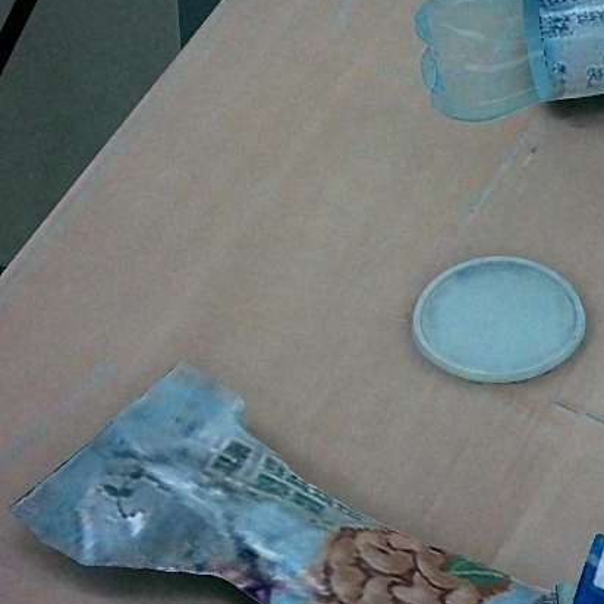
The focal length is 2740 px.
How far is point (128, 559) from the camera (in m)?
1.06
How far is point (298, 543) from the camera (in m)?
1.05
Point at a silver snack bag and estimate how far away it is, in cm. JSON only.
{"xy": [248, 529], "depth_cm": 106.3}
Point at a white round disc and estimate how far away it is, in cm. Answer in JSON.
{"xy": [481, 308], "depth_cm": 118.0}
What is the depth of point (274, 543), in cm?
105.8
